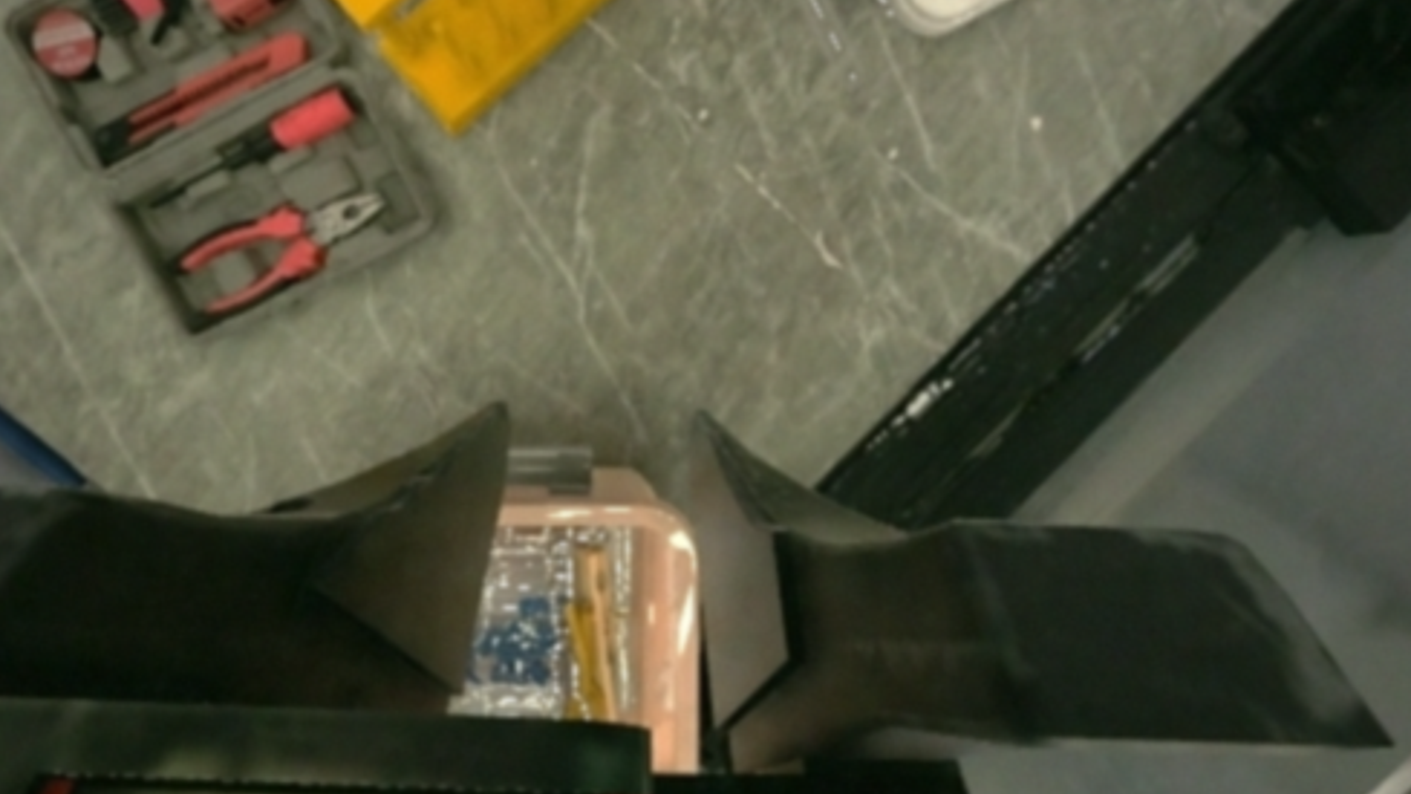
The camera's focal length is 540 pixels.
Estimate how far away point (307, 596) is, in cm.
6.2
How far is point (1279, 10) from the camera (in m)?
0.39
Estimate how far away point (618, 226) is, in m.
0.40
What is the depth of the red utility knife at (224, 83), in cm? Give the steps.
Physical span ≈ 16.2 cm
Edges: (98, 149), (308, 40)
Span in pixels = sqrt((308 - 98)^2 + (149 - 40)^2) = 237 px
Distance = focal length * physical span / span in pixels = 540 * 16.2 / 237 = 36.9 cm
